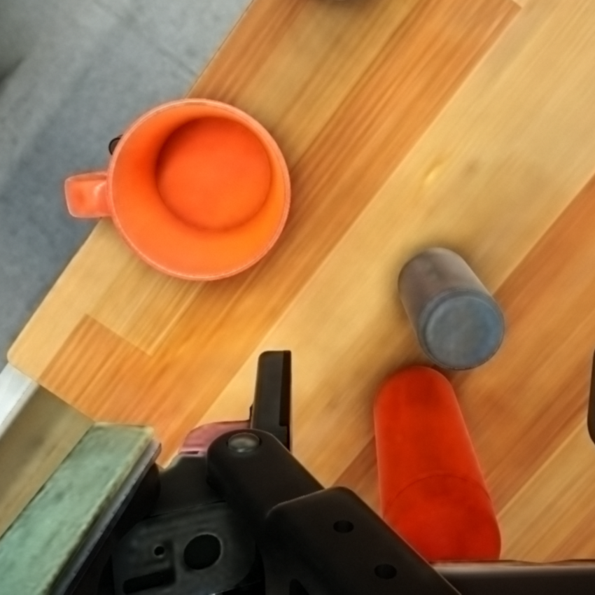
To get the tool pointing straight at the orange cup, which way do I go and by how much? Measure in inches. Answer: Left 3.2 inches, then up 1.0 inches
what's the in-plane offset to pixel (554, 398) from the tool tip's line
Measure in inches. Answer: Right 2.7 inches, then down 2.5 inches
Is pixel (379, 241) or the small grey cylinder at (465, 312) nearer my end effector? Answer: The small grey cylinder at (465, 312)
how far forward must the claw go to be level with the orange cup
Measure in inches. Answer: 4.6 inches
